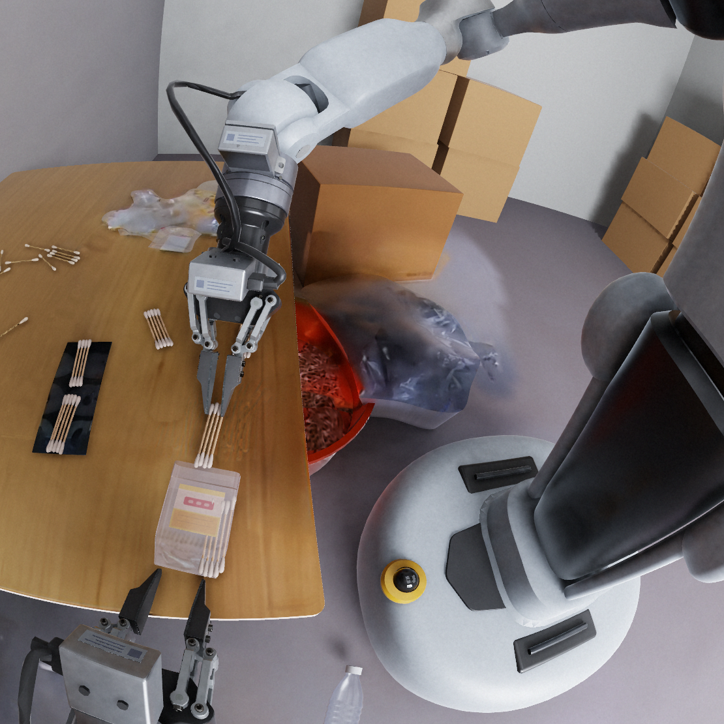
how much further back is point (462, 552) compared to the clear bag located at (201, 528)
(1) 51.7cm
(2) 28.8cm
(2) 28.8cm
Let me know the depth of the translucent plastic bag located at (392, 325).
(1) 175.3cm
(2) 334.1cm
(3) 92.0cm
(3) 92.0cm
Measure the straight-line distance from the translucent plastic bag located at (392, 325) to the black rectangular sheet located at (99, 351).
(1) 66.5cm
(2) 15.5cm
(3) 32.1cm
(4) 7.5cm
(1) 66.5cm
